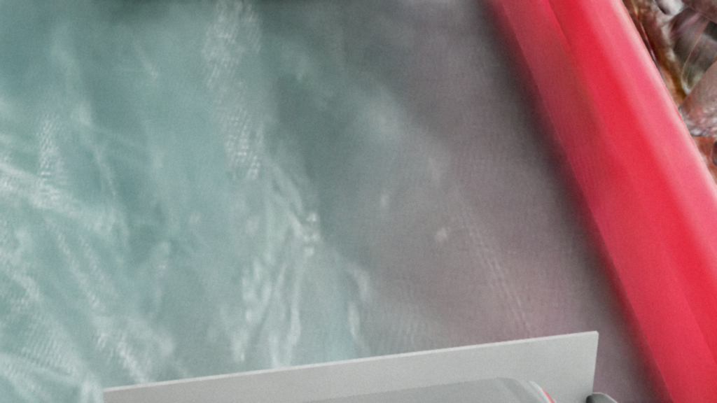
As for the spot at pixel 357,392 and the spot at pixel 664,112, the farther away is the spot at pixel 664,112.
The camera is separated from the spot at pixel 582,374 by 10.6 centimeters.
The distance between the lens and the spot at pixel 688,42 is 27.2 centimeters.
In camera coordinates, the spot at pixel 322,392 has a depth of 9.8 centimeters.
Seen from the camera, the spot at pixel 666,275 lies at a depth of 22.9 centimeters.
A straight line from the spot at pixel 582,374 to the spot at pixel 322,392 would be 3.3 centimeters long.
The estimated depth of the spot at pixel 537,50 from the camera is 27.9 centimeters.
